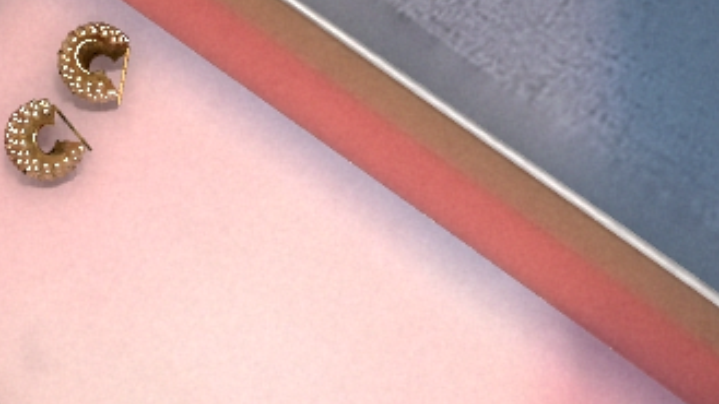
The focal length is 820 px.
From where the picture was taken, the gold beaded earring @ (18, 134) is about 17.2 cm away.
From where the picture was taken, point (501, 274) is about 19.8 cm away.
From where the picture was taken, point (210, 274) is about 18.5 cm away.
